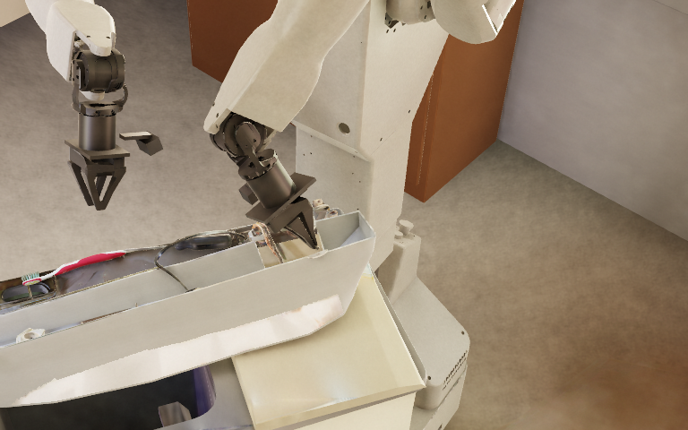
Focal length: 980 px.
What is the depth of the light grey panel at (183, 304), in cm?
155.9
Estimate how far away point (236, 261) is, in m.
1.552
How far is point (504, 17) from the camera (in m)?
1.611
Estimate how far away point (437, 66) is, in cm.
312.0
